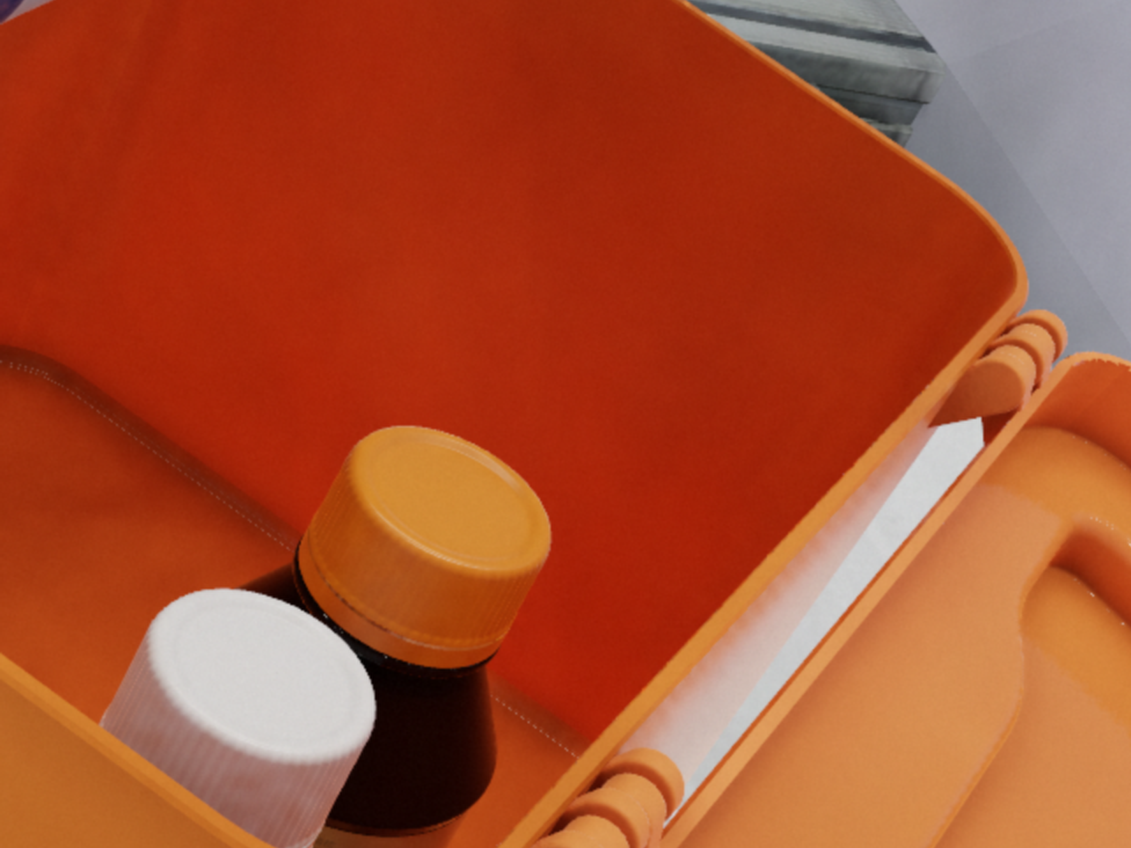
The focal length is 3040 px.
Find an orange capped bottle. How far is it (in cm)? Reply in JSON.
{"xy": [433, 560], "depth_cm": 37.4}
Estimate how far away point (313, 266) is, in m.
0.507
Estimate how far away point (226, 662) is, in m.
0.338
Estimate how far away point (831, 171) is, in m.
0.466
